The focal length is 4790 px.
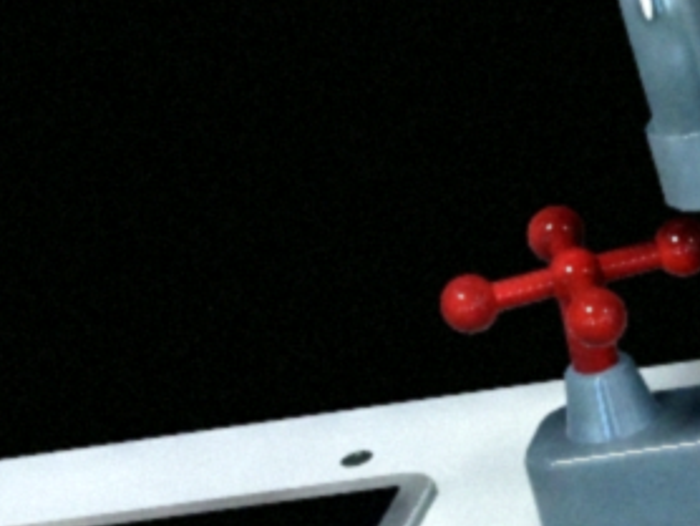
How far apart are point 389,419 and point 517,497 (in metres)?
0.07

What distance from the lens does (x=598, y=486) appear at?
105.7 cm

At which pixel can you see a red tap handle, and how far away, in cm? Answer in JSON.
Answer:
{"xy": [676, 237], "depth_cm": 104.9}

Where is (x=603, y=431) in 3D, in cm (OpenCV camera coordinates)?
(5.6, 3.7, 105.7)

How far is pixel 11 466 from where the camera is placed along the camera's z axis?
120.2 centimetres

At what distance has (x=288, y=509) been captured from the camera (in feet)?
3.67

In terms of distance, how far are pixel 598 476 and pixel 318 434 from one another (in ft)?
0.41

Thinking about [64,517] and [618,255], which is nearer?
[618,255]

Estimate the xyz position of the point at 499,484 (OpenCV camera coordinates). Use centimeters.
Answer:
(3.5, 5.1, 110.6)

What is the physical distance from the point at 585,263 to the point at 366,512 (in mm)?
94

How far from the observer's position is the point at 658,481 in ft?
3.45

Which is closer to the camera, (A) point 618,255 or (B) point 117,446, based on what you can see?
(A) point 618,255

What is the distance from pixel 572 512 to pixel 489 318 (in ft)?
0.16

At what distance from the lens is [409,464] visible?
113.2cm

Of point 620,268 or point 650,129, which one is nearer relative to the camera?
point 650,129

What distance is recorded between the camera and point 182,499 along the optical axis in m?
1.15

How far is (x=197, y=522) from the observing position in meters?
1.13

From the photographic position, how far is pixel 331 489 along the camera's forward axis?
3.686 feet
